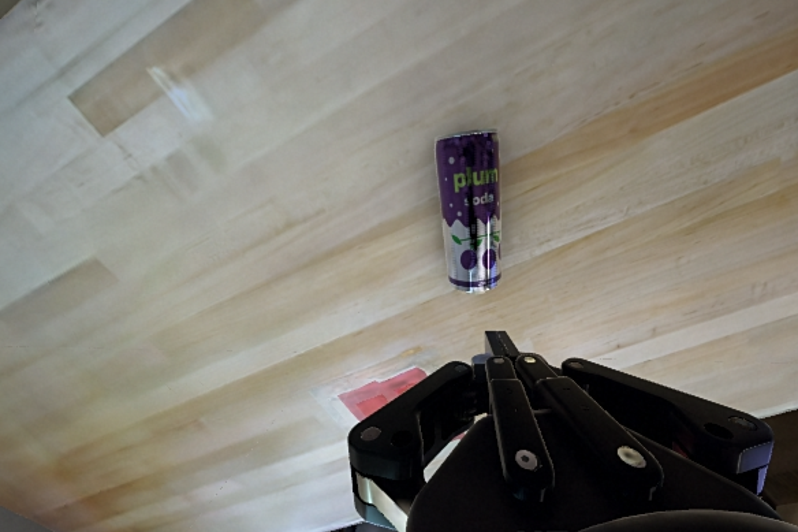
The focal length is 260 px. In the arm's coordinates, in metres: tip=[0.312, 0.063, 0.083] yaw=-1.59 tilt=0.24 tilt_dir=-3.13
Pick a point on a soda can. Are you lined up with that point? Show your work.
Soda can: pixel (476, 166)
Going straight down, the gripper lands at: (477, 290)
Gap right in the picture ≈ -0.002 m
Gap up in the picture ≈ 0.104 m
Picture right, in the arm's axes = (cos(yaw), sin(yaw)) = (cos(-1.59), sin(-1.59)) = (-0.019, -1.000)
Picture up, in the arm's axes = (-sin(yaw), cos(yaw)) = (1.000, -0.019)
Move = gap right · picture right + gap up · picture up = -0.002 · (-0.019, -1.000) + 0.104 · (1.000, -0.019) = (0.104, 0.000) m
New position = tip + move = (0.312, 0.063) + (0.104, 0.000) = (0.416, 0.063) m
Distance to move = √(0.104² + 0.000²) = 0.104 m
Lined up (within 0.02 m)? 0.104 ≥ 0.02, so no
